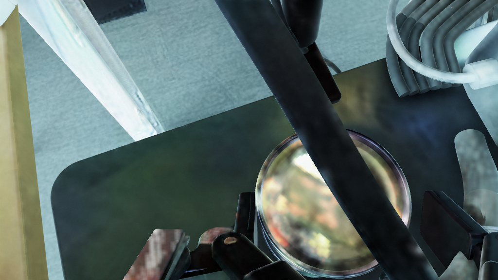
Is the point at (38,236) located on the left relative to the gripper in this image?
Yes.
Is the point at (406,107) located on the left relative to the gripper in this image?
No.
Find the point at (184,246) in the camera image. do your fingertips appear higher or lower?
Higher.
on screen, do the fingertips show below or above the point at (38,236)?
Above.
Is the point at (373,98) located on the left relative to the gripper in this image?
No.
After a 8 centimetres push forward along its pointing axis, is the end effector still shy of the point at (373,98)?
No.
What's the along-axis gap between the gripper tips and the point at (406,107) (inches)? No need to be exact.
2 inches.
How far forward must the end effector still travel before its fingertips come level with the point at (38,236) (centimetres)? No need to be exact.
6 centimetres.
